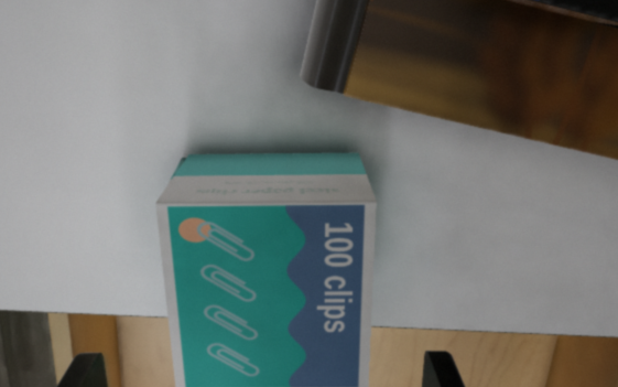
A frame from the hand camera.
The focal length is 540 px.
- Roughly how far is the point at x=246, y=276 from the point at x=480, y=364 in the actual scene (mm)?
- About 336 mm.
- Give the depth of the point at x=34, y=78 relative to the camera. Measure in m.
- About 0.211 m.
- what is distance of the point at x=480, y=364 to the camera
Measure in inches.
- About 17.7 in.
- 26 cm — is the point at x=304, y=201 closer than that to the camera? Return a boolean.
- True
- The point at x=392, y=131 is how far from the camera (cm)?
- About 22.0 cm.
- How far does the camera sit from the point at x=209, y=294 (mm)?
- About 181 mm.
